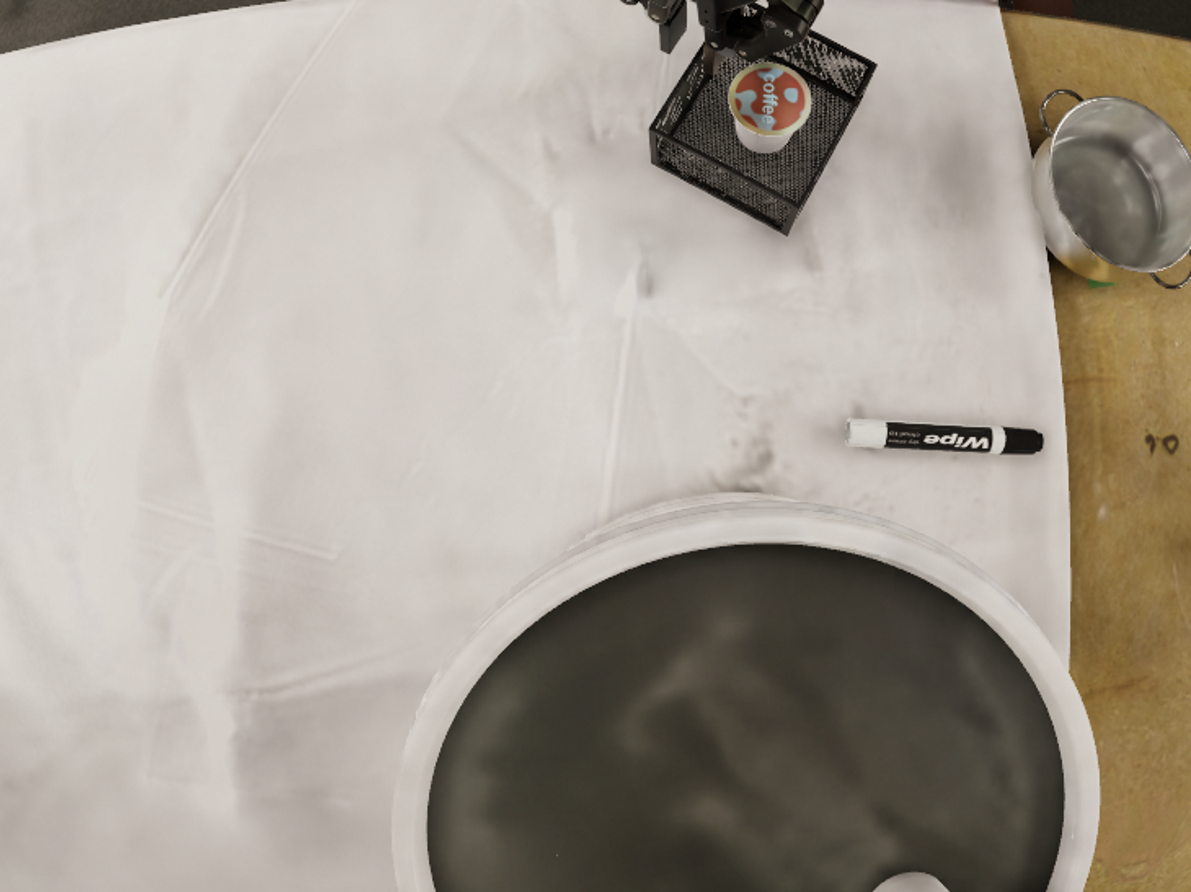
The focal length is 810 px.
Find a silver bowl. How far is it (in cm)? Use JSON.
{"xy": [1092, 206], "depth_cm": 50.3}
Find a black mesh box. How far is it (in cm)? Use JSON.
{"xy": [672, 131], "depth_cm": 51.5}
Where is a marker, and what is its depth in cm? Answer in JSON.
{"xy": [971, 439], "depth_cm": 46.4}
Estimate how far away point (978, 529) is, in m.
0.471
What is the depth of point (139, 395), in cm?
50.8
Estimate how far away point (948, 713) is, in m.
0.291
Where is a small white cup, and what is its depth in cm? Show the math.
Pixel: (757, 116)
Edge pixels: (734, 78), (795, 130)
Size in pixels = sqrt((795 - 734)**2 + (130 - 78)**2) = 80 px
True size ~ 4.9 cm
Depth = focal length * true size / size in pixels = 810 * 4.9 / 80 = 49.6 cm
